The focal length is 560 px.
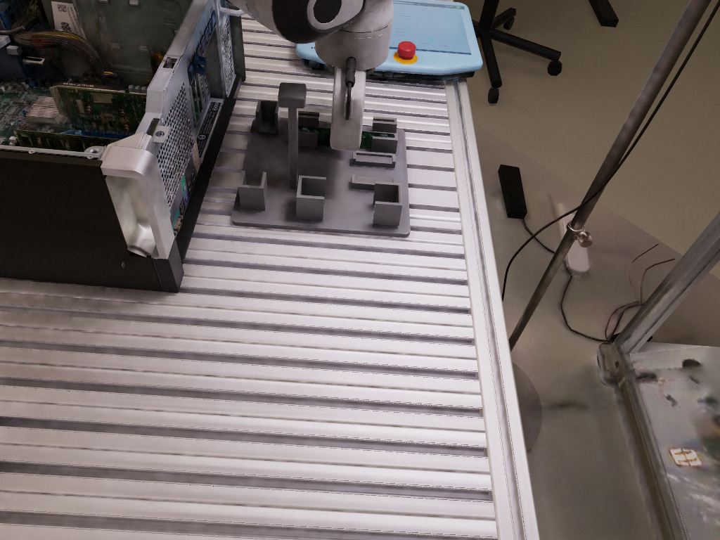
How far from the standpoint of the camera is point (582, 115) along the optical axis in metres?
2.09

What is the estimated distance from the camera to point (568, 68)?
7.547ft

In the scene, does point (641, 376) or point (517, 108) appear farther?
point (517, 108)

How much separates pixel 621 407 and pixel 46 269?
4.109ft

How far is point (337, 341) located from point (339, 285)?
0.07 meters

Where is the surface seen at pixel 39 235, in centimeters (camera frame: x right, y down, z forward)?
(-31.3, -3.3, 54.8)

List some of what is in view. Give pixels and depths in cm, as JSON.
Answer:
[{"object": "grey parts holder tray", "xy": [299, 168], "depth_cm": 74.6}, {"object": "graphics card", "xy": [95, 98], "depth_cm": 68.0}]

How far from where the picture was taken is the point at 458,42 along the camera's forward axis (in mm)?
931

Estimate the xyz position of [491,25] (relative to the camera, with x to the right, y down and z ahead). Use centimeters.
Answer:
(51.1, -94.7, 217.3)

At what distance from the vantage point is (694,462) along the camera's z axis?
115.9 cm

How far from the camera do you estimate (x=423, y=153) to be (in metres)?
0.80

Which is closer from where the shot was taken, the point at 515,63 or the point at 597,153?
the point at 597,153

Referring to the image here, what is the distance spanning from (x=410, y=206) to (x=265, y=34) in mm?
454

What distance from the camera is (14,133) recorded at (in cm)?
67.7

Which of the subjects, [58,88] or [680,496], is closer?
[58,88]

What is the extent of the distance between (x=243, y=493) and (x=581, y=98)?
211.3 centimetres

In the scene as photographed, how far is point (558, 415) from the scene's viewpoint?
1309 mm

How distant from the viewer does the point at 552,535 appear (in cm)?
113.8
